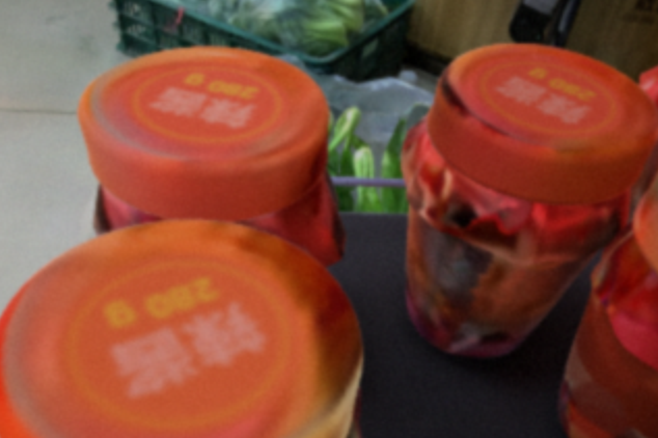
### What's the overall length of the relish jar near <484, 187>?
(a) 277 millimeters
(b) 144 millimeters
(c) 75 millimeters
(b) 144 millimeters

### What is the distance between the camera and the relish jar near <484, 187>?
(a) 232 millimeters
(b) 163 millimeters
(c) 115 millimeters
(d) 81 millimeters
(a) 232 millimeters

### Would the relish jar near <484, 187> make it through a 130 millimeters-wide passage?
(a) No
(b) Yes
(b) Yes

